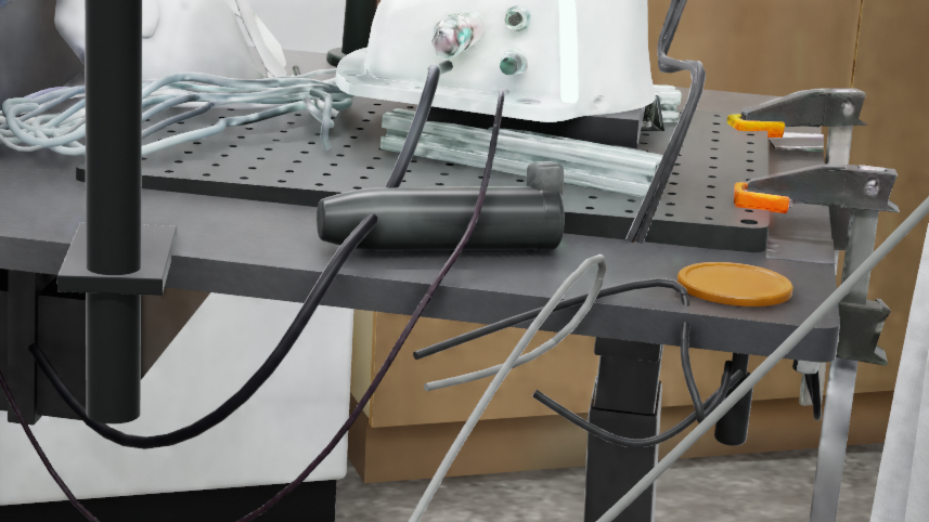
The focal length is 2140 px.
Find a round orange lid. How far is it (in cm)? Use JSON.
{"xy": [705, 281], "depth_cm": 127.7}
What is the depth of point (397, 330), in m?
2.947
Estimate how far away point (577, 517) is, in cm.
298.1
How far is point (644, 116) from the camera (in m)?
1.594
